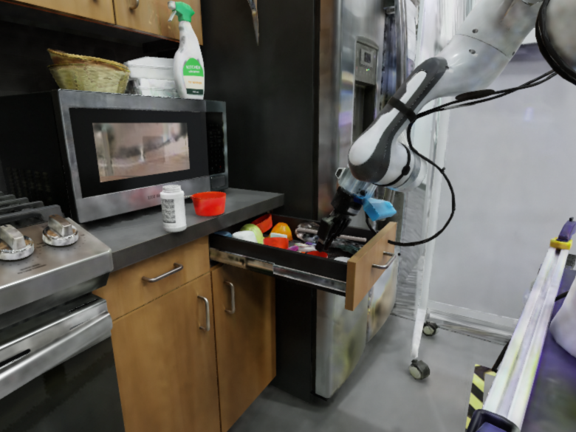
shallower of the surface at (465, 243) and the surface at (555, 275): The surface at (555, 275)
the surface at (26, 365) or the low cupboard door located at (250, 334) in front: The surface at (26, 365)
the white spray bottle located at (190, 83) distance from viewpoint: 41.4 inches
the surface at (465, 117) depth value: 56.0 inches
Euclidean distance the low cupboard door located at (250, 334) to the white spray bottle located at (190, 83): 33.3 inches
